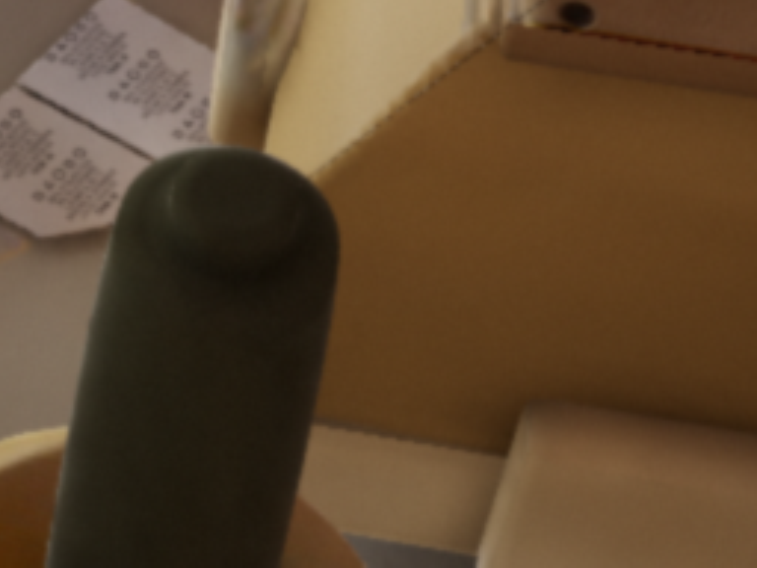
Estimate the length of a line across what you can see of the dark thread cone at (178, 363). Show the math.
Physical size: about 4.8 cm
Edge pixels: (86, 345), (318, 391)
Size in pixels = sqrt((318 - 86)^2 + (391 - 345)^2) = 237 px
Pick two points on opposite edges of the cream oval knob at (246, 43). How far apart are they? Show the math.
Physical size: about 2.2 cm
Edge pixels: (219, 39), (292, 51)
Size in pixels = sqrt((292 - 219)^2 + (51 - 39)^2) = 74 px
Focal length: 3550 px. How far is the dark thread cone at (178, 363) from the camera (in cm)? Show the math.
Distance from the camera = focal length * physical size / size in pixels = 3550 * 4.8 / 237 = 71.9 cm
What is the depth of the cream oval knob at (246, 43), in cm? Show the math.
Distance from the camera = focal length * physical size / size in pixels = 3550 * 2.2 / 74 = 105.5 cm
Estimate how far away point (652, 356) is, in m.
1.023
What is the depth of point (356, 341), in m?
1.041
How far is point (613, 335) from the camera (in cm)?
101.9
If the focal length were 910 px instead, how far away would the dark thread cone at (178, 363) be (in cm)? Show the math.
Distance from the camera = focal length * physical size / size in pixels = 910 * 4.8 / 237 = 18.4 cm
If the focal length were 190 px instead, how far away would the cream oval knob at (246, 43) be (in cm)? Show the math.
Distance from the camera = focal length * physical size / size in pixels = 190 * 2.2 / 74 = 5.6 cm
